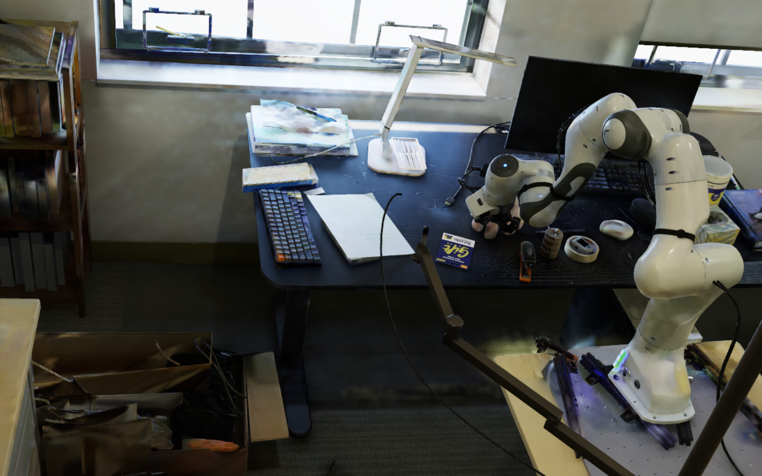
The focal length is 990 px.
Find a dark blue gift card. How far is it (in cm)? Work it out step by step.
Location: (453, 244)
Edges: (439, 246), (471, 255)
Size in pixels = sqrt((471 - 439)**2 + (255 - 246)**2) = 33 px
True size ~ 9.1 cm
Depth = focal length * true size / size in pixels = 990 * 9.1 / 33 = 273.0 cm
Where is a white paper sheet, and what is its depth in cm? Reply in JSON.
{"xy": [352, 210], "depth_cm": 279.3}
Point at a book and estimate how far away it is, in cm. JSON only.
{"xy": [55, 44], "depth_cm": 278.8}
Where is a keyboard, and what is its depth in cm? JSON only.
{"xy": [283, 210], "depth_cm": 273.5}
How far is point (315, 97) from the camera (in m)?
3.277
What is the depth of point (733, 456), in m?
2.254
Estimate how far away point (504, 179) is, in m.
2.482
